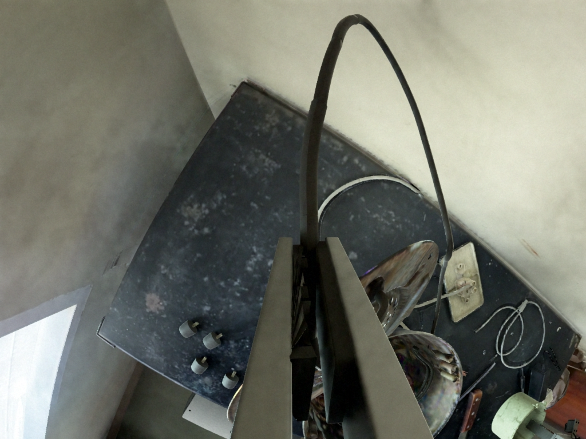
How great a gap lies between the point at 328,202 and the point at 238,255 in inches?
5.47

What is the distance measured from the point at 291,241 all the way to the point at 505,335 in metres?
0.576

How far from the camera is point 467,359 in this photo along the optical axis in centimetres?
43.1

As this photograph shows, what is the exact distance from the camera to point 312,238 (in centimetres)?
8.0

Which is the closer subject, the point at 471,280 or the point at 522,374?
the point at 471,280

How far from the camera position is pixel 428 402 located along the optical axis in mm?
287

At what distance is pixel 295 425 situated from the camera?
0.388m

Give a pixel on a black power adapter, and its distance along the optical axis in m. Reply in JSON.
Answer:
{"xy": [541, 370], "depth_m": 0.418}

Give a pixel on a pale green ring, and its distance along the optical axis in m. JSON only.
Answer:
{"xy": [510, 421], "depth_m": 0.332}

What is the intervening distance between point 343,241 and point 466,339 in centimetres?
30.2

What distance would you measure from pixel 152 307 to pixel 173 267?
68 mm

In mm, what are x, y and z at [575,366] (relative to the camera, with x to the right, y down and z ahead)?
(1035, 540, 618)

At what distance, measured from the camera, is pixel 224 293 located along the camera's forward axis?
37.9 cm

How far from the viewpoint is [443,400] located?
0.881 ft

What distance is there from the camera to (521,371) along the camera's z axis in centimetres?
44.5

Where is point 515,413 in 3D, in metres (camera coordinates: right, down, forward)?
(0.397, 0.346, 0.333)

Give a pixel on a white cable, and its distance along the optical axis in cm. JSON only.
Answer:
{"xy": [521, 306], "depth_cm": 42.6}

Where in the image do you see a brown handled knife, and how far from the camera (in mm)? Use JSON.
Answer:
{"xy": [475, 400], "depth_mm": 416}

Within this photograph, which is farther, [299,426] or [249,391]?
[299,426]

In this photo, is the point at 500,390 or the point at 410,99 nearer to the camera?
the point at 410,99

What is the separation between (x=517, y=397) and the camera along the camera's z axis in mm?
363

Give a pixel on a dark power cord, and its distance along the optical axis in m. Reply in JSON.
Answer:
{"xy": [328, 68], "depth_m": 0.090}
